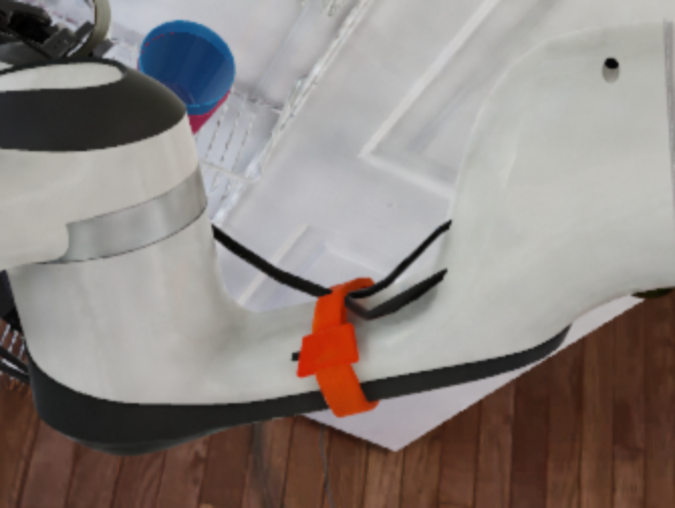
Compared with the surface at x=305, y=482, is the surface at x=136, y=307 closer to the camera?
Yes.

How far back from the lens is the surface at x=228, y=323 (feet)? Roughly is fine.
About 2 feet.

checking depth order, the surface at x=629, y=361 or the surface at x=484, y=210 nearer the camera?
The surface at x=484, y=210.

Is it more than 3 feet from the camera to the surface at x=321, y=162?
Yes.

